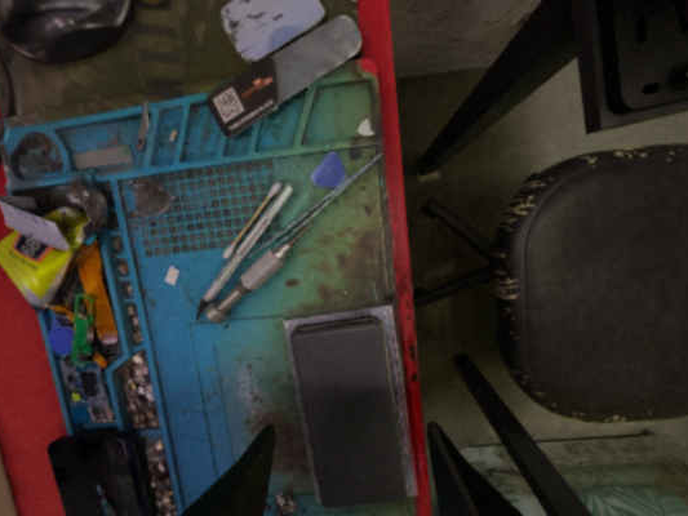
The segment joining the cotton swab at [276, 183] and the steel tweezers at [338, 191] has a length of 1.9 inches.
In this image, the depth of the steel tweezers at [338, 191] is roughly 7.5 inches.
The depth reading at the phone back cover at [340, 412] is 7.9 inches.
